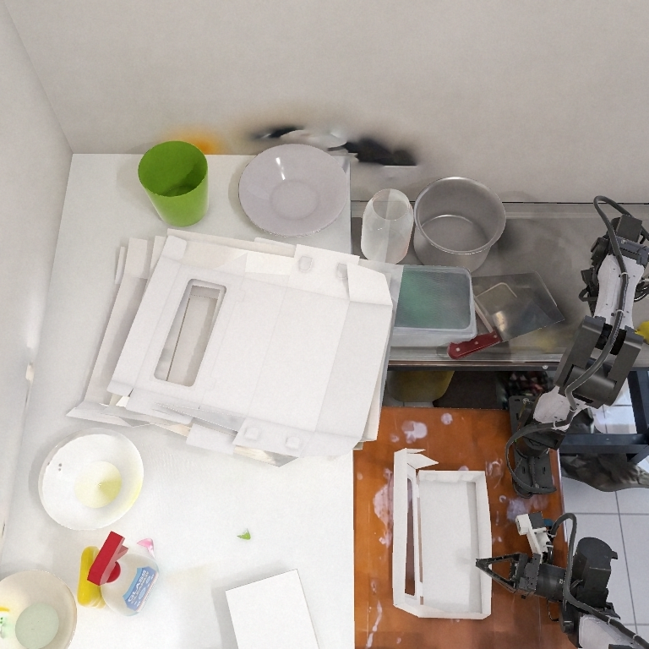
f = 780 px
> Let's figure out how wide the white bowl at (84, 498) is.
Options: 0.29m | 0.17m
0.17m
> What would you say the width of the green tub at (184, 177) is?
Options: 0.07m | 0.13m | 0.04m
0.13m
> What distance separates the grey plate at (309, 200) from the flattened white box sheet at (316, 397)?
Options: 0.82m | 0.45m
0.45m
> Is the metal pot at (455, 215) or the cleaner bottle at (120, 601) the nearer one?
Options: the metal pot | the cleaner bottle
the cleaner bottle
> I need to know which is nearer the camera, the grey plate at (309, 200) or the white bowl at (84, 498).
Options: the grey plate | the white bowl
the white bowl
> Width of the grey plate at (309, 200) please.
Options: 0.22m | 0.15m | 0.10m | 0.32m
0.22m
